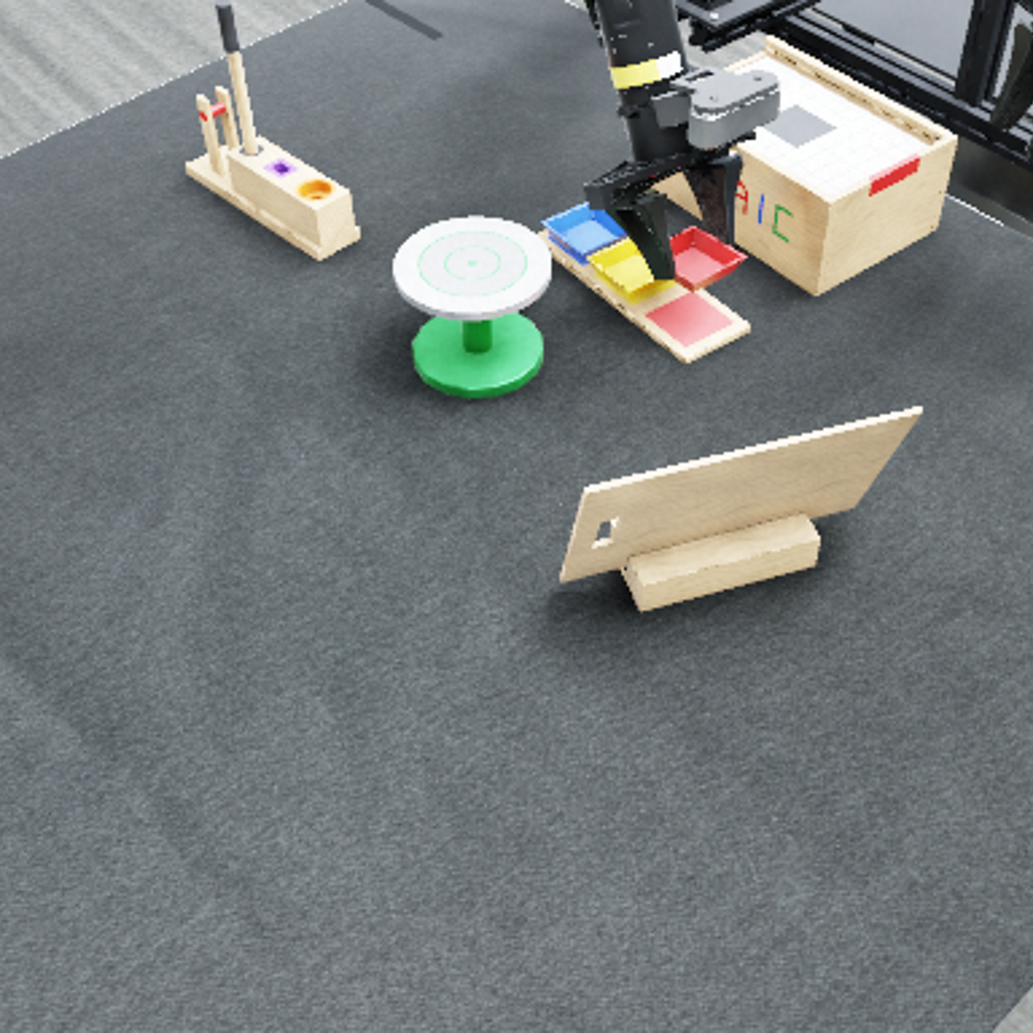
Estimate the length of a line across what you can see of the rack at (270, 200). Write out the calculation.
Real span ≈ 6.7 cm
Edge pixels: (244, 209), (290, 153)
Span in pixels = √((290 - 244)² + (209 - 153)²) = 72 px
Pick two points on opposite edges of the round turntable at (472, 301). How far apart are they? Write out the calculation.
Real span ≈ 14.1 cm
Edge pixels: (472, 218), (472, 397)
Span in pixels = 397 - 218 = 179 px
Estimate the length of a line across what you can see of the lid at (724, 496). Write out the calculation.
Real span ≈ 22.1 cm
Edge pixels: (570, 535), (890, 455)
Span in pixels = √((890 - 570)² + (535 - 455)²) = 330 px
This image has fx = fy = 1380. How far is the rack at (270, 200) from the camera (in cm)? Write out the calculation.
Distance = focal length × real span / span in pixels = 1380 × 6.7 / 72 = 128.4 cm
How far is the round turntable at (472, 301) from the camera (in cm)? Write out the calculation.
Distance = focal length × real span / span in pixels = 1380 × 14.1 / 179 = 108.7 cm
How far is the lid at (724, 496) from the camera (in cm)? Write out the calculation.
Distance = focal length × real span / span in pixels = 1380 × 22.1 / 330 = 92.4 cm
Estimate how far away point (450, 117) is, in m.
1.369
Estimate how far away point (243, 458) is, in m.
1.040
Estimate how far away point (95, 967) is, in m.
0.766
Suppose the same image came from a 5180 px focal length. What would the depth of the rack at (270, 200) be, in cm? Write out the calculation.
Distance = focal length × real span / span in pixels = 5180 × 6.7 / 72 = 482.0 cm
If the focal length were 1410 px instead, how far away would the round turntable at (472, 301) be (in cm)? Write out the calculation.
Distance = focal length × real span / span in pixels = 1410 × 14.1 / 179 = 111.1 cm
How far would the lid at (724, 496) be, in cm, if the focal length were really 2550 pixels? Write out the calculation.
Distance = focal length × real span / span in pixels = 2550 × 22.1 / 330 = 170.8 cm
